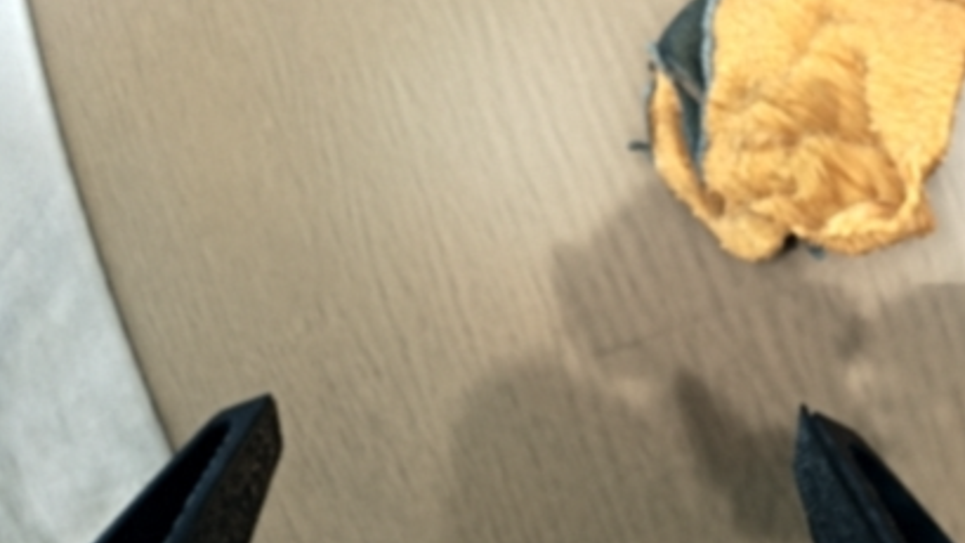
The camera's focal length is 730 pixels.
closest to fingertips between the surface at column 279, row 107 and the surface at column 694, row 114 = The surface at column 694, row 114
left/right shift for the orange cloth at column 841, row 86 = 4.1 inches to the right
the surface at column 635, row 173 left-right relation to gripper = Right
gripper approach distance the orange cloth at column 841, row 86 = 5.9 inches
